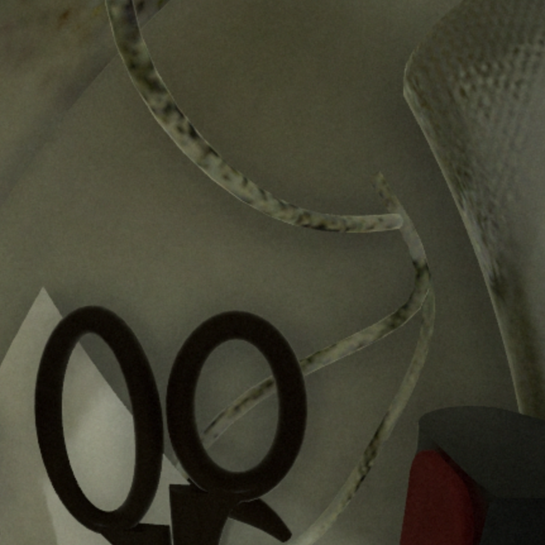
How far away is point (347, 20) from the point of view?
0.356 feet

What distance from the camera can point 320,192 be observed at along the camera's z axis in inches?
4.03

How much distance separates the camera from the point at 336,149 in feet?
0.34

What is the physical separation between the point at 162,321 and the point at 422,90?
3.33 inches

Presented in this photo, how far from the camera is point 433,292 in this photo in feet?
0.34

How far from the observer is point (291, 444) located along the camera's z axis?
0.09m

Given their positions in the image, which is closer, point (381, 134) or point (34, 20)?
point (34, 20)

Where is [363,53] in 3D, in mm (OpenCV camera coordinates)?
(30, -68, 108)

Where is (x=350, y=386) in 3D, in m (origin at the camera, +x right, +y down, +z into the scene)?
(0.021, 0.030, 0.099)

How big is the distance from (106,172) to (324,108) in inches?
2.50

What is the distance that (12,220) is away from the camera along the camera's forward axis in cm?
9.4

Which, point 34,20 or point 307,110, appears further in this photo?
point 307,110

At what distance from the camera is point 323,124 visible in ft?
0.34

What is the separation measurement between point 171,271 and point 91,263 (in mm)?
22

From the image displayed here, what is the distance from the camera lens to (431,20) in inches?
4.41

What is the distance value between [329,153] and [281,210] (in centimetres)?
3.6

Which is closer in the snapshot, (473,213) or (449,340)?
(473,213)

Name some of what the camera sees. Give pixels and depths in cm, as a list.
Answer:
- dark handled scissors [194,530]: 8.2 cm
- speckled off-white cord [120,25]: 4.7 cm
